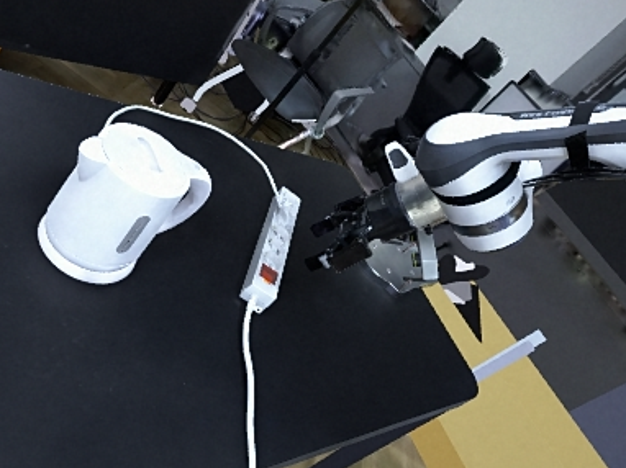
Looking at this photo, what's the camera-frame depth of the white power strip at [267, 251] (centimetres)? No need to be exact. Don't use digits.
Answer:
Ninety-one centimetres.
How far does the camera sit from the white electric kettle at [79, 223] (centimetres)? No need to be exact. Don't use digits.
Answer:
Sixty-two centimetres.
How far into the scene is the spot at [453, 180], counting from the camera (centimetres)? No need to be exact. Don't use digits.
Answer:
Fifty-eight centimetres.
